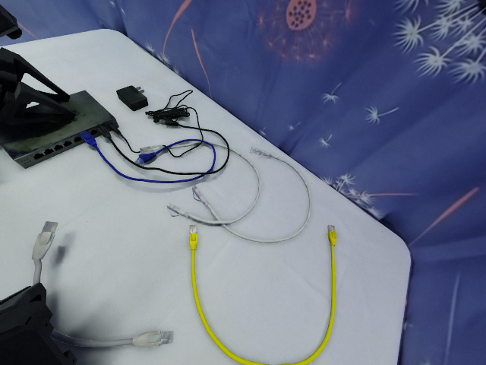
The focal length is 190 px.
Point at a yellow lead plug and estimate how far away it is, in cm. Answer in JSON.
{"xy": [194, 240], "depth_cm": 29.2}
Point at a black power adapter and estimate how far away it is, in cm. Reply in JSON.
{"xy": [133, 99], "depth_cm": 39.9}
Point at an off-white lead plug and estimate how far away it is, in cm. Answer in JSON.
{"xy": [143, 338], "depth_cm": 21.9}
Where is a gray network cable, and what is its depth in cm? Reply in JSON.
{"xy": [121, 342], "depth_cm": 21.1}
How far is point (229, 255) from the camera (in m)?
0.30
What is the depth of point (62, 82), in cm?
40.5
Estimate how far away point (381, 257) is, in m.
0.37
